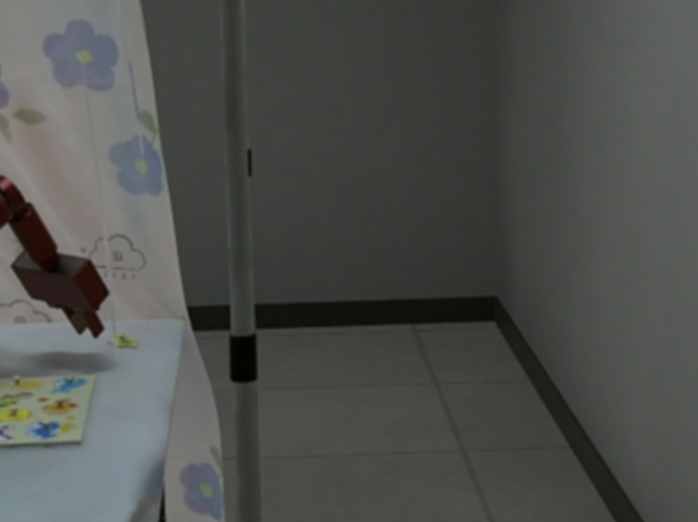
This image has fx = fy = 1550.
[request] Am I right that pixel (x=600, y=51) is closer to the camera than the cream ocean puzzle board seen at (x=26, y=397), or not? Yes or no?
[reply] No.
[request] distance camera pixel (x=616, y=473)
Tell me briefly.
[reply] 3.7 metres from the camera.
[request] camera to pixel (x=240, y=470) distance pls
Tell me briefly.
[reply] It's about 1.6 metres away.
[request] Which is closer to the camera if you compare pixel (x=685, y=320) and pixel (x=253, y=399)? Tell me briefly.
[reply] That's pixel (x=253, y=399).
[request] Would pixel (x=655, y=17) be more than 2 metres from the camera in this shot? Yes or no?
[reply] Yes.
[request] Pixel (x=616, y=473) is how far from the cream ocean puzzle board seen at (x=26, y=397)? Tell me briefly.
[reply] roughly 1.9 metres
